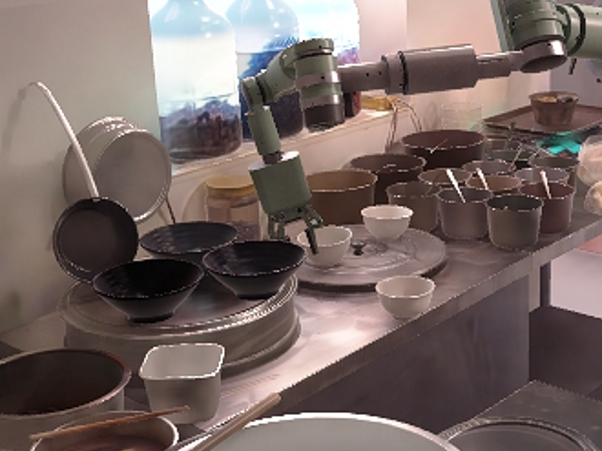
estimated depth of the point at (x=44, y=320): 2.14 m
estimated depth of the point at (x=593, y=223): 2.51 m
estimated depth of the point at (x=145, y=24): 2.21 m
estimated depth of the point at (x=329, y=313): 2.09 m
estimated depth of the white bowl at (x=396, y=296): 2.08 m
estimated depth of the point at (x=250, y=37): 2.51 m
